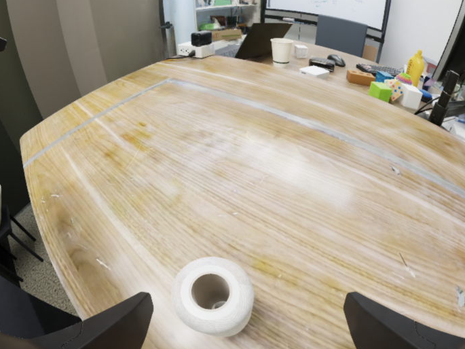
**Distance between end-effector fingertips and the white string spool? Roughly is fine.**
6 centimeters

**Is the gripper more to the left than pixel column 265, row 183 is? True or false?**
true

**Need the left-right offset of pixel column 351, row 346 wrt the fingertips. Roughly is fine.**
10 centimeters to the right

**How much up or down, in tool terms, separates the jaws' aim from pixel column 351, row 346? Roughly is fine.**
12 centimeters down

**To aim straight at pixel column 246, row 161, how far up or down in the gripper frame should the gripper travel? Roughly is fine.**
4 centimeters up

